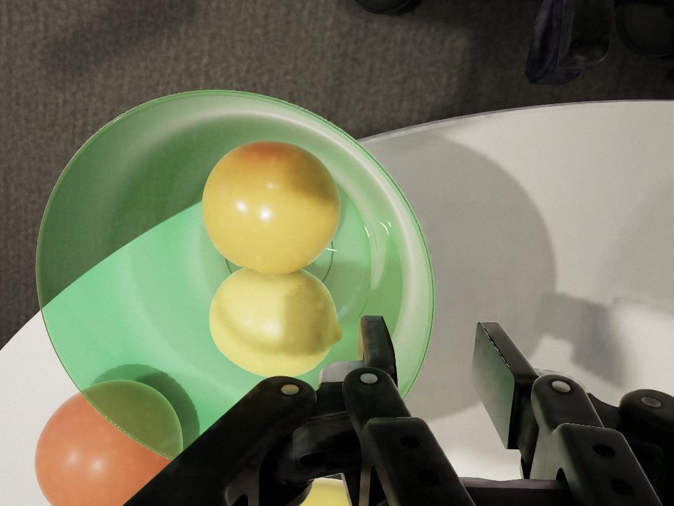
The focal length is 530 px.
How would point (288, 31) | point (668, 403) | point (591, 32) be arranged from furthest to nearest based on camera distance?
point (288, 31), point (591, 32), point (668, 403)

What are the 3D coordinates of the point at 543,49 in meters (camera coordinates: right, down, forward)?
(0.110, -0.108, 0.281)

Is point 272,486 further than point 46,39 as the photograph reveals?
No

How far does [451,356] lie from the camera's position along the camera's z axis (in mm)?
279

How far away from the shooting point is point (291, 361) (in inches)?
9.12

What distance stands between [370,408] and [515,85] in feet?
3.057

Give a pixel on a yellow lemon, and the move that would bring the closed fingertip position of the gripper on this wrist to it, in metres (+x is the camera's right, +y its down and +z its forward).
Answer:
(305,320), offset (-0.043, 0.000, 0.059)

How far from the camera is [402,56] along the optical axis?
93.8cm

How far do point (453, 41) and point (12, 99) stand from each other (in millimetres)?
863

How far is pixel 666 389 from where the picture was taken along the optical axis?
0.269 m

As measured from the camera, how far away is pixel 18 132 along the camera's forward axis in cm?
106.5

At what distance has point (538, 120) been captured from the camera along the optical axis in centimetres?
24.4

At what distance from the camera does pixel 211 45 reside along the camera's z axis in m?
0.974

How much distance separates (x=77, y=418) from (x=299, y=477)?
0.592 ft

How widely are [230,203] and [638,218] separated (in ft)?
0.623

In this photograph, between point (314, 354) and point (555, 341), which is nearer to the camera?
point (314, 354)

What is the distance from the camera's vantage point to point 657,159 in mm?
242

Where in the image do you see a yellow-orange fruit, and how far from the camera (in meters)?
(257, 227), 0.209 meters

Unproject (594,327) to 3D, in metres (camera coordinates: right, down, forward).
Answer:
(0.130, 0.038, 0.265)
